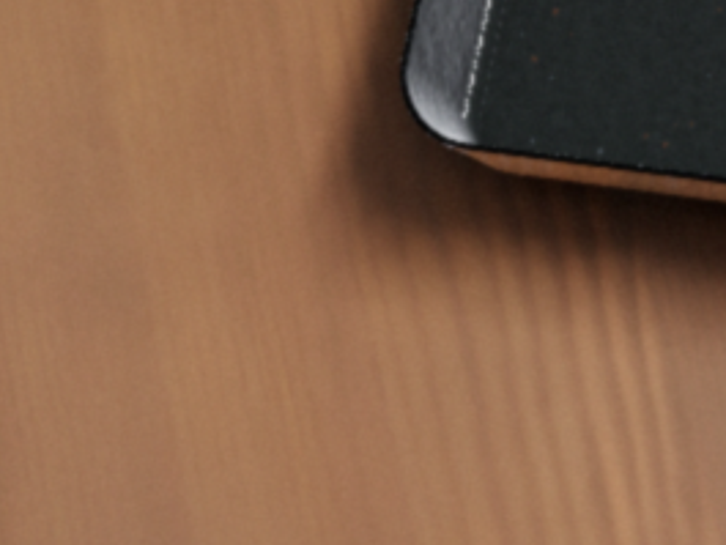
What's the range from the camera to the spot at column 267, row 121? Reply in plain English. The spot at column 267, row 121 is at a depth of 25.8 inches.
Distance of the spot at column 513, row 494 from camera < 60 inches? Yes.
So how far away from us is the spot at column 299, row 488 in this picture? Reply in plain English. From the look of it, the spot at column 299, row 488 is 24.5 inches from the camera.
Say how far the spot at column 267, row 121 is from the spot at column 450, row 518. Reply in plain English. Between the spot at column 267, row 121 and the spot at column 450, row 518, the distance is 5.2 inches.
